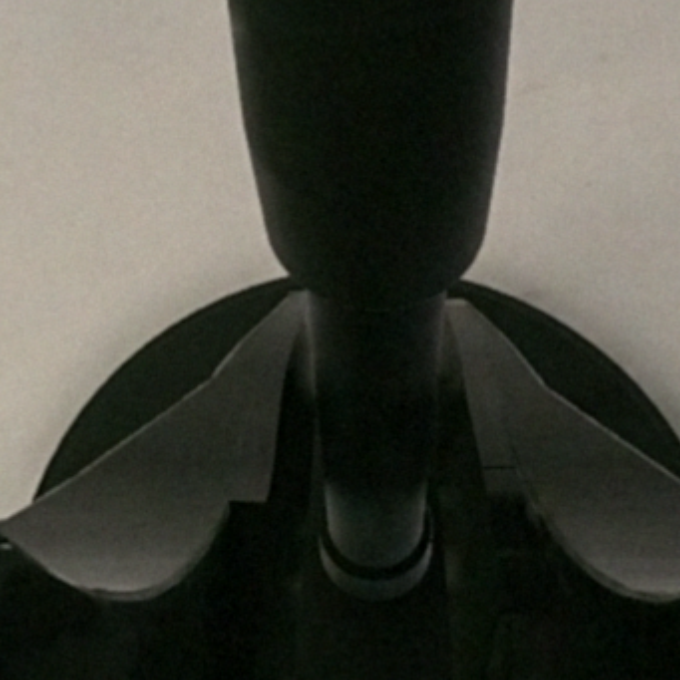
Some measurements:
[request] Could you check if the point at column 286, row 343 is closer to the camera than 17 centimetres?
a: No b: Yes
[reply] b: Yes
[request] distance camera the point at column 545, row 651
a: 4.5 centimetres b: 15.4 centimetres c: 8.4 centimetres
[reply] c: 8.4 centimetres
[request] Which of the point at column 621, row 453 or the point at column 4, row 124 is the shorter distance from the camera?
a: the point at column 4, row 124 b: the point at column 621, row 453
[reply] b: the point at column 621, row 453
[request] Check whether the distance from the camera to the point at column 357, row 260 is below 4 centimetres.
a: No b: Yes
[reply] a: No
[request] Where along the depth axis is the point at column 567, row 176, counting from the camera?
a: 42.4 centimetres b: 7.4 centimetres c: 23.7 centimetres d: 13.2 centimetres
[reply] c: 23.7 centimetres
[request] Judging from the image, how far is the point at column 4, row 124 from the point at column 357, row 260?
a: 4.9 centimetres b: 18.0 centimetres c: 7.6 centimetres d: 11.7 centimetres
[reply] b: 18.0 centimetres
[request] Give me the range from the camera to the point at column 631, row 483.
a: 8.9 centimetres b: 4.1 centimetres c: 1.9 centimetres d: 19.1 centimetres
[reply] a: 8.9 centimetres
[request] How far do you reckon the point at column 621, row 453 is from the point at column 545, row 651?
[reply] 1.9 centimetres
